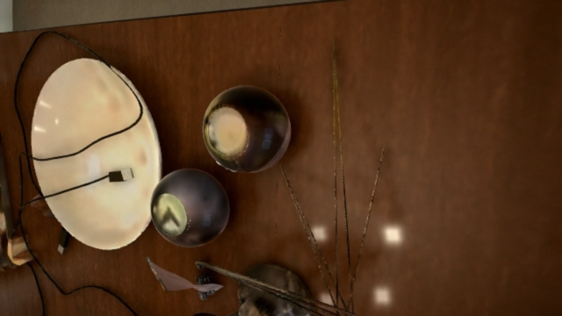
nearer the camera, the round candle holder at 237,118 or the wire ornament at 253,283: wire ornament
camera-to-black candle holder at 197,213 distance (centimeters): 31.7
range to the black cable at 125,175 (centimeters): 41.3
the spot at 145,12 range from camera (centimeters): 137.2
lens-to-spot at 147,3 distance (centimeters): 136.0
d_depth(the spot at 34,6, the spot at 289,127) (centimeters): 135.7
the round candle holder at 237,118 → the wire ornament at 253,283 length (centimeters): 13.3
camera depth of the spot at 425,242 (centimeters): 28.7
